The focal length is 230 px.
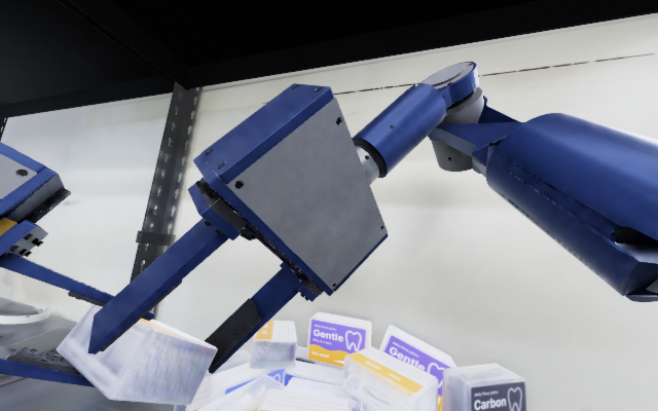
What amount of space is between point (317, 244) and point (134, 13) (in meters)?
0.575

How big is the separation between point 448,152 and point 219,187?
0.743 ft

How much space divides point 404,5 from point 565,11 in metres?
0.227

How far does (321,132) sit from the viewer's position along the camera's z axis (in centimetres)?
13.5

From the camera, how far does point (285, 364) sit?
0.296 meters

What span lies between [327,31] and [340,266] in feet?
1.435

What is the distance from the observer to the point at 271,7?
0.394 metres

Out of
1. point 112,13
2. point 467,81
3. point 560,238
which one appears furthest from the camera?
point 112,13

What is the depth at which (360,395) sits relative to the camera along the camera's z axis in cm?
24.5

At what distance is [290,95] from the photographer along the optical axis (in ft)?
0.474

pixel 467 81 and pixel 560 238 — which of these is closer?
pixel 560 238

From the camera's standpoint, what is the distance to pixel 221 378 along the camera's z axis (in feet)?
0.887

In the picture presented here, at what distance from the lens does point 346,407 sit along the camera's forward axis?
0.222m

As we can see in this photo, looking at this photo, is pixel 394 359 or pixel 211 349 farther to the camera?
pixel 394 359

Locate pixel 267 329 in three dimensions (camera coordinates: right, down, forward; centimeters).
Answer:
(-8.9, 18.0, 33.7)

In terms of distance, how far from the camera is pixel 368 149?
19.2cm

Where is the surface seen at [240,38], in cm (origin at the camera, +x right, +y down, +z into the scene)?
(-17.6, -33.1, 46.0)
